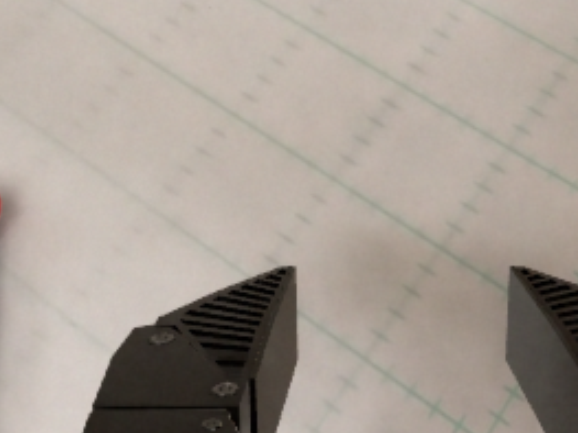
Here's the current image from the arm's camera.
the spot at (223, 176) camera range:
26.6 centimeters.
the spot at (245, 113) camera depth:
27.4 centimeters.
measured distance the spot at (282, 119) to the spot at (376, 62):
4.6 centimeters.
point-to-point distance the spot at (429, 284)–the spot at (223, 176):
9.1 centimeters.
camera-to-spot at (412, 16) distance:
27.8 centimeters.
